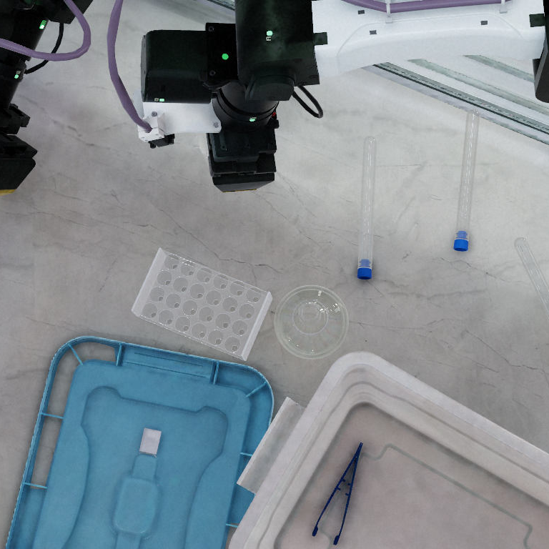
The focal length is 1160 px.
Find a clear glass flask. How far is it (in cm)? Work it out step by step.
Position in the image: (315, 322)
Edges: (285, 295), (337, 348)
Size in the image = sqrt((337 - 285)^2 + (348 - 295)^2) = 74 px
Actual size: about 7.7 cm
Depth = focal length * actual size / size in the image = 1160 * 7.7 / 74 = 120.7 cm
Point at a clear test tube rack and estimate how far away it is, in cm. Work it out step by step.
Position in the image: (161, 265)
Edges: (144, 280), (260, 327)
Size in the image = sqrt((260 - 144)^2 + (327 - 280)^2) = 125 px
Actual size: about 13.5 cm
Depth = focal length * actual size / size in the image = 1160 * 13.5 / 125 = 125.3 cm
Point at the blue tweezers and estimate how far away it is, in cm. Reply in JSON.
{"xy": [359, 450], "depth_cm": 120.9}
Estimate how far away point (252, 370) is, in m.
1.238
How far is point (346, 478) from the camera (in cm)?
121.4
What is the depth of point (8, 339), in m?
1.265
